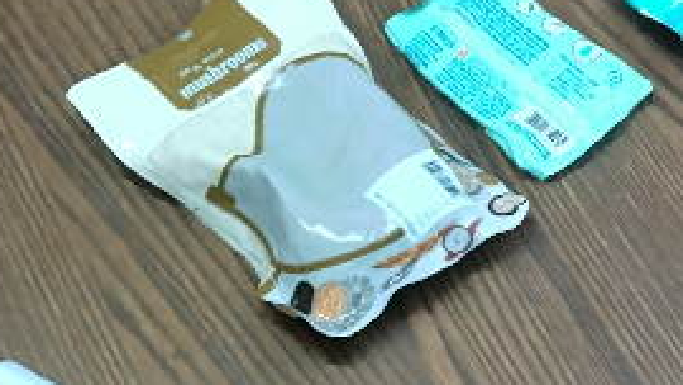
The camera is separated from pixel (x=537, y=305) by 39 inches.
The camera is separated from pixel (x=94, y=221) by 41 inches.
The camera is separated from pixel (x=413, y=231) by 39 inches.
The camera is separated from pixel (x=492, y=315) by 39 inches.
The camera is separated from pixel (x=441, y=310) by 39 inches.
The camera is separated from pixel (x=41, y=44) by 44 inches.
